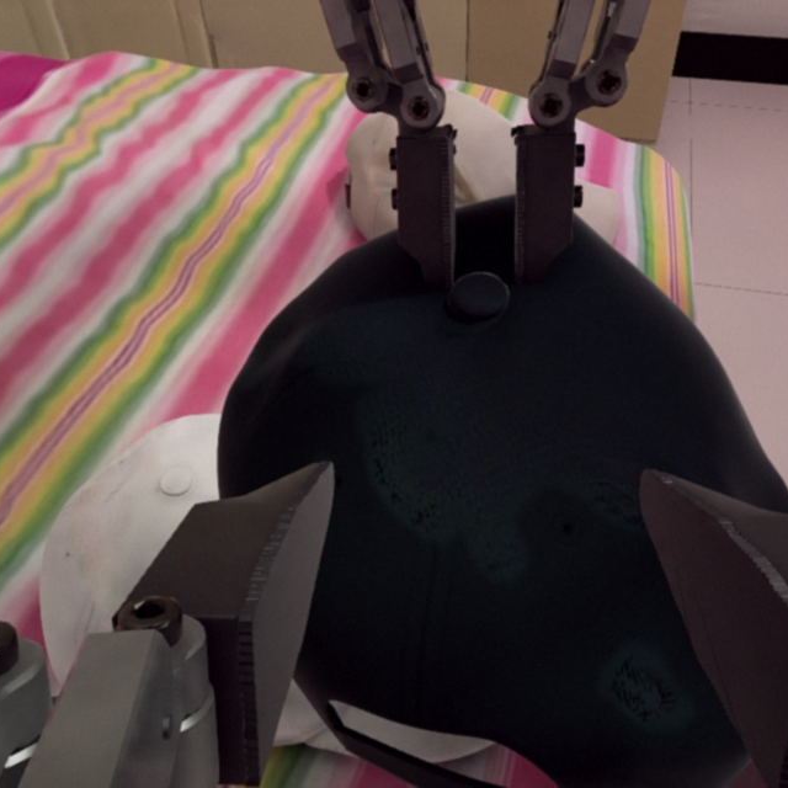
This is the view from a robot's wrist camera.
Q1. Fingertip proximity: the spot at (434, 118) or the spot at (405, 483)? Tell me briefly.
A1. It's the spot at (405, 483) that's closer.

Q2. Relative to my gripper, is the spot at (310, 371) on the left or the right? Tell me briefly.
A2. I'd say left.

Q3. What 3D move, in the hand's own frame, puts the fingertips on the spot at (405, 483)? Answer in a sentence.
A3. The gripper should go 0.6 in to the left, 0.7 in down and 1.5 in forward.

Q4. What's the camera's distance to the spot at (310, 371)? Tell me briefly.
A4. Roughly 7.7 in from the viewpoint.

